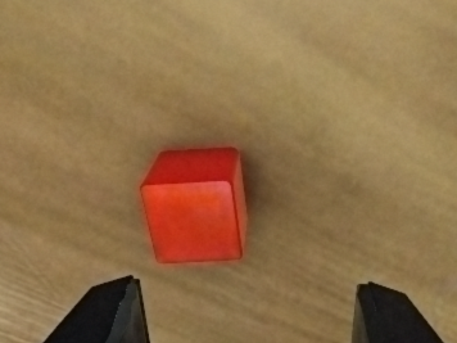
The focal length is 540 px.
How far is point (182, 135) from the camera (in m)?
0.190
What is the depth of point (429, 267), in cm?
21.4
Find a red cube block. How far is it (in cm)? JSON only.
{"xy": [181, 183], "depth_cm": 16.5}
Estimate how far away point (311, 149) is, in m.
0.192
